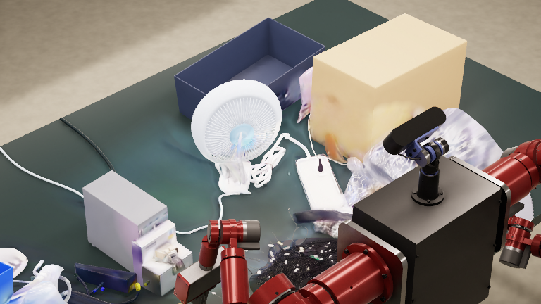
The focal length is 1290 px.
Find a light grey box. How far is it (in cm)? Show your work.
Location: (156, 253)
Opposite edges: (130, 291), (141, 189)
Span in the image = √((141 - 130)² + (291 - 189)²) = 103 px
Physical span ≈ 27.5 cm
Distance = focal length · physical span / span in the image = 1290 · 27.5 / 103 = 344.4 cm
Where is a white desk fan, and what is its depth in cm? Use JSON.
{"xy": [249, 112], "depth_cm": 370.8}
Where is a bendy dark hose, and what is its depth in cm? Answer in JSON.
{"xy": [80, 132], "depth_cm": 401.8}
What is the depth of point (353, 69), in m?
3.787
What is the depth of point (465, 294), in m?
2.926
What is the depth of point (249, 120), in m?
3.721
